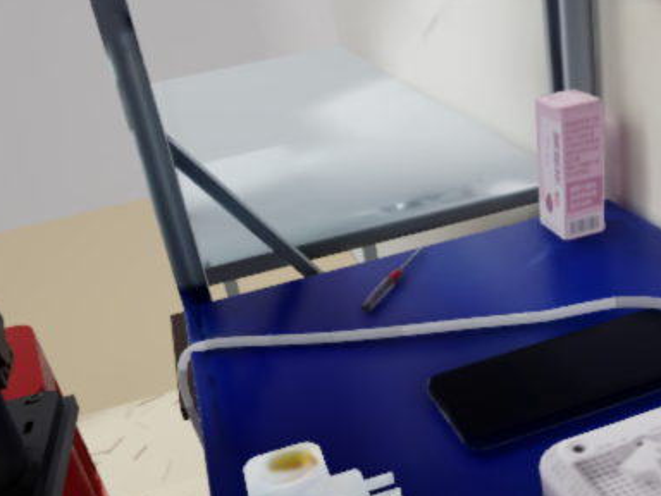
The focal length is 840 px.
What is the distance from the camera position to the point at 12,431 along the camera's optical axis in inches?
19.06

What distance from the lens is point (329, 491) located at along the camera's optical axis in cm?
40.3

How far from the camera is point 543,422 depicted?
1.531 ft

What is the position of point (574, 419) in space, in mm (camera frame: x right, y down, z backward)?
(141, 99, -474)

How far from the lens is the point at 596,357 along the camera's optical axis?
0.513 meters

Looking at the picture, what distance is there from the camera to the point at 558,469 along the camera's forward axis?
38.8 cm

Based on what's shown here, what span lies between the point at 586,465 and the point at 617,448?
0.019m

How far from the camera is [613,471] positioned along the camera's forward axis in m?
0.372

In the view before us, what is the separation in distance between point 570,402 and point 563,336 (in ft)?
0.255

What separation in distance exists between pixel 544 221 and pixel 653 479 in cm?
40.9

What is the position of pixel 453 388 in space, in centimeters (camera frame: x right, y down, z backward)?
(7.6, 8.7, -51.3)

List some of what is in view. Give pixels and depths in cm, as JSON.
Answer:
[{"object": "black smartphone", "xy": [556, 381], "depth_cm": 49.7}, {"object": "pink box", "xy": [560, 178], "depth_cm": 69.9}]

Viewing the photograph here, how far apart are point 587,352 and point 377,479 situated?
0.173m

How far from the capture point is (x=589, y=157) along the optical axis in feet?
2.276

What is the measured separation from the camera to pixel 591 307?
570mm
